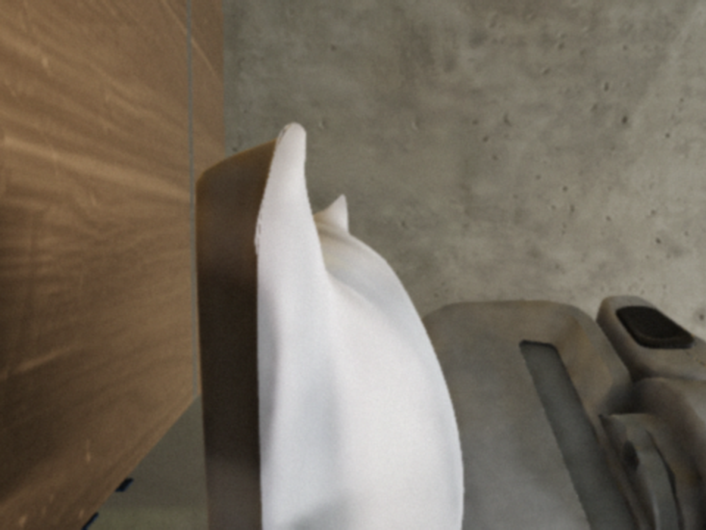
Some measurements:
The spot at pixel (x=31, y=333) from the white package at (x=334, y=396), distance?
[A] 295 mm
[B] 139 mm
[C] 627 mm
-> A
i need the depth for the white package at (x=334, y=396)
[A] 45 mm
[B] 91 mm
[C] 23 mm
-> B
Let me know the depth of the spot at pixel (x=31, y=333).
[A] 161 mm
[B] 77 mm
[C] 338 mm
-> C
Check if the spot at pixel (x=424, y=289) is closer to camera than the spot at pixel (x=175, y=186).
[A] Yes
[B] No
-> B
